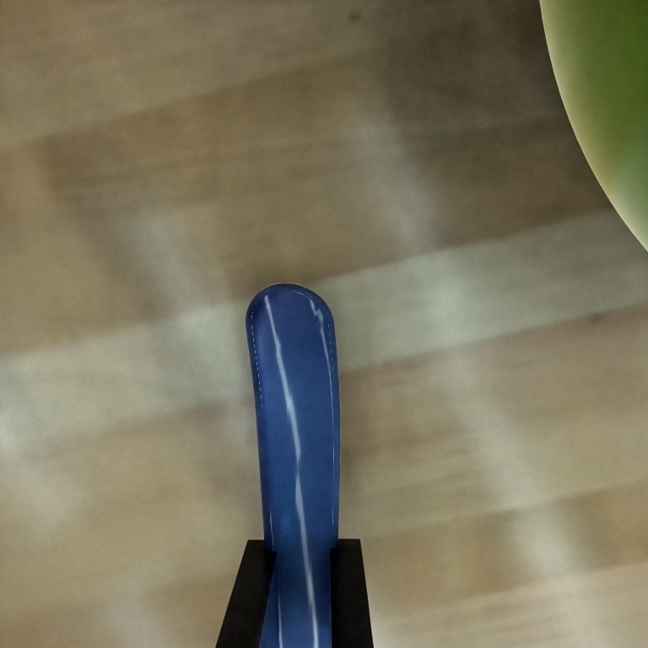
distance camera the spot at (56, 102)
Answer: Approx. 10.5 cm.
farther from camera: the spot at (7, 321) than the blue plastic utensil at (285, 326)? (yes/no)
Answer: Yes.
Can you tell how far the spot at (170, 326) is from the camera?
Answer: Approx. 11.4 cm.
